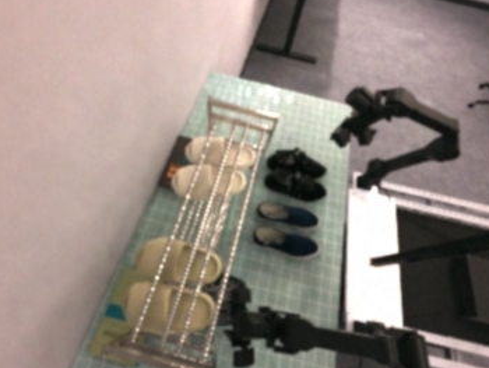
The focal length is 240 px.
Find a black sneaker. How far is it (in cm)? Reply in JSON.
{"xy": [280, 185], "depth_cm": 99.0}
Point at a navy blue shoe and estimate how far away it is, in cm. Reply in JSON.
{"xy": [312, 223], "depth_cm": 95.4}
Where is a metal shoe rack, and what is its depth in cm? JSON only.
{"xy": [169, 363], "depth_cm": 44.1}
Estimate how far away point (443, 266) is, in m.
1.010
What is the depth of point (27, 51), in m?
0.357
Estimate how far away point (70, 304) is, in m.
0.647
